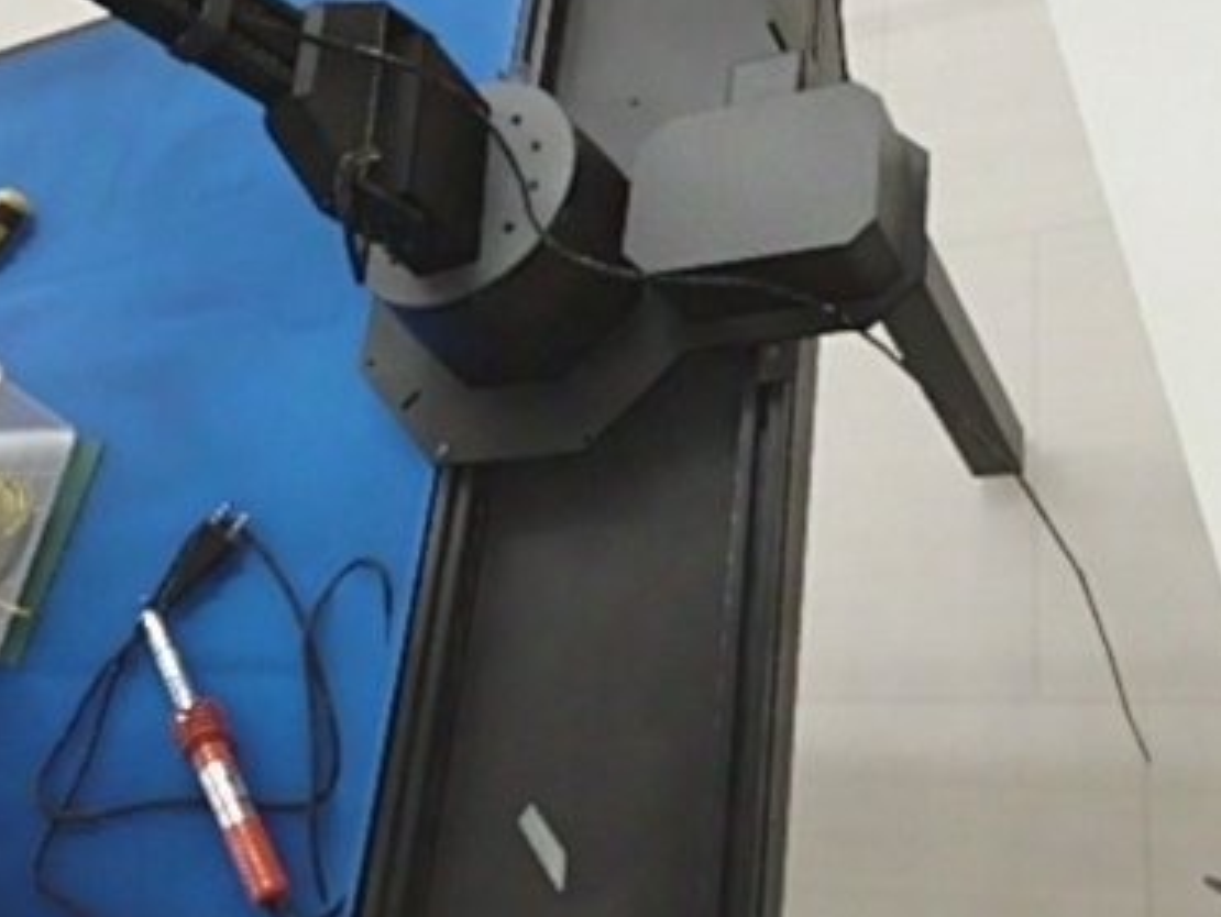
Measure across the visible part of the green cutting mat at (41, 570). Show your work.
Physical size ≈ 14.3 cm
Endpoints: (6, 665), (89, 442)
Size in the image = sqrt((89 - 6)^2 + (665 - 442)^2) = 238 px
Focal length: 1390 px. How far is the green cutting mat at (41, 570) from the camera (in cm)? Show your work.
Depth = focal length * physical size / size in the image = 1390 * 14.3 / 238 = 83.5 cm
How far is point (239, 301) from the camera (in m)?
0.854
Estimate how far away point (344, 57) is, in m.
0.573
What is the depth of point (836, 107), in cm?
59.6
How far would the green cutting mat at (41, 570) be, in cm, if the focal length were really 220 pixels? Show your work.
Depth = focal length * physical size / size in the image = 220 * 14.3 / 238 = 13.2 cm
